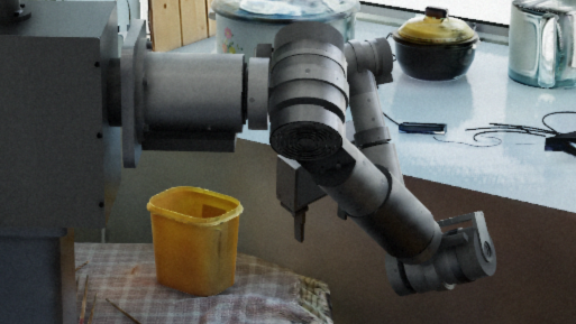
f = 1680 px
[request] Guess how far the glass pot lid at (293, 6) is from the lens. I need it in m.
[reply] 3.17
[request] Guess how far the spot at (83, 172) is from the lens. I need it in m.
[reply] 2.13
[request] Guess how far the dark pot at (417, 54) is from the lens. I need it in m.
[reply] 3.25
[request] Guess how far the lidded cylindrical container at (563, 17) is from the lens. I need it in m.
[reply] 3.18
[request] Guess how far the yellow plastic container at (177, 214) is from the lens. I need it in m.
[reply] 2.76
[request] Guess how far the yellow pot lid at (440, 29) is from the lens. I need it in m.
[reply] 3.25
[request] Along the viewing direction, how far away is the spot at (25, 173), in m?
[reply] 2.13
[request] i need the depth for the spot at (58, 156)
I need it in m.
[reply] 2.12
